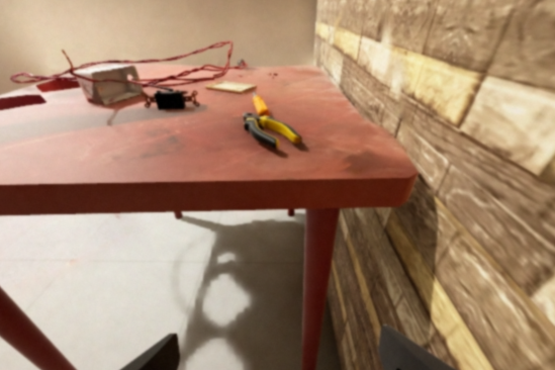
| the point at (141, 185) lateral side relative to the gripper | Left. |
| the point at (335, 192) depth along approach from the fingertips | 19 cm. |
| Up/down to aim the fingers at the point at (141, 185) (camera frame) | Up. |
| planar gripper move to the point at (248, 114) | 5 cm left, 12 cm up. |
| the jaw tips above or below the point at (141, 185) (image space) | Below. |
